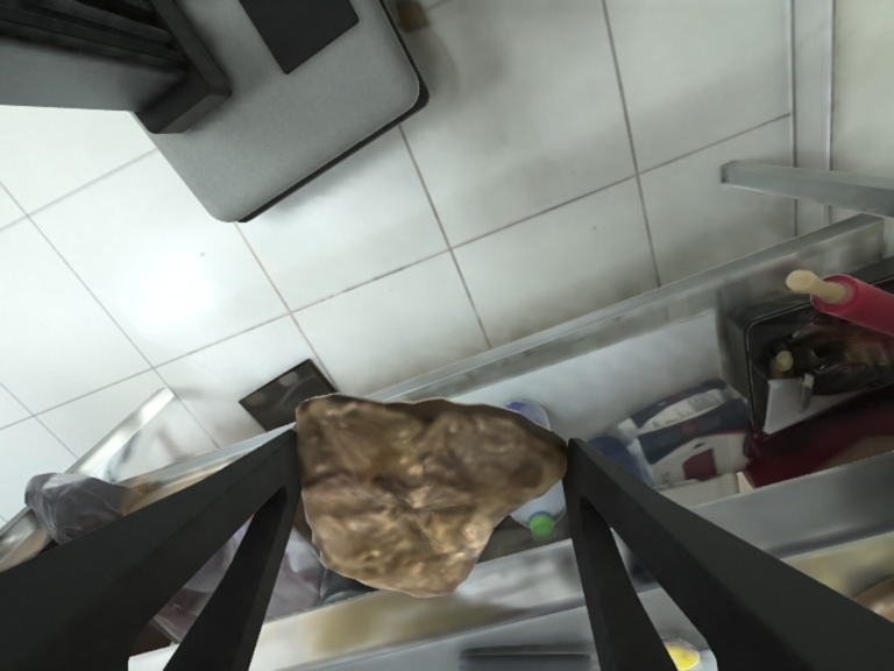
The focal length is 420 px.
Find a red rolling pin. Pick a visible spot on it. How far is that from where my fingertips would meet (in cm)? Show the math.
Where the fingertips would meet: at (435, 451), depth ≈ 11.5 cm
Red rolling pin: at (856, 308), depth ≈ 51.6 cm
Forward = object depth − fingertip depth = 51.6 − 11.5 = 40.1 cm
Right of the fingertips ≈ 50.5 cm
Down from the fingertips ≈ -6.5 cm
Straight-line distance = √(forward² + right² + down²) = √(40.1² + 50.5² + (-6.5)²) = 64.8 cm
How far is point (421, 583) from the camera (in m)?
0.131
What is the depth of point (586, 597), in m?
0.097
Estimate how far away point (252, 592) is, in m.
0.088
